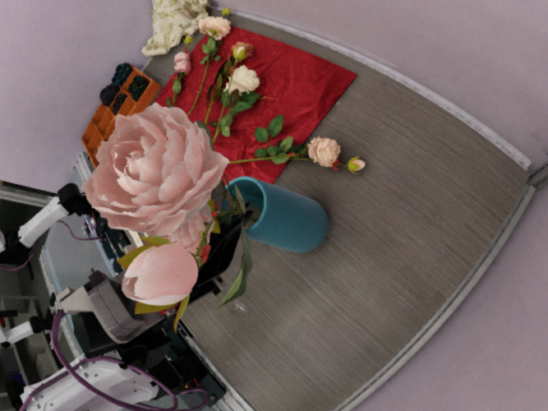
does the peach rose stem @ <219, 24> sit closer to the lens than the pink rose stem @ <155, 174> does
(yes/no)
no
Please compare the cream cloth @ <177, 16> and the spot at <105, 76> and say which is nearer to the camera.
the cream cloth @ <177, 16>
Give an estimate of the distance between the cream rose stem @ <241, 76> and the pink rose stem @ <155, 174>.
roughly 51.8 centimetres
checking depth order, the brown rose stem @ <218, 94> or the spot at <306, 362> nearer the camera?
the spot at <306, 362>
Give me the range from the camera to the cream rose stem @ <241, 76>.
roughly 56.9 centimetres
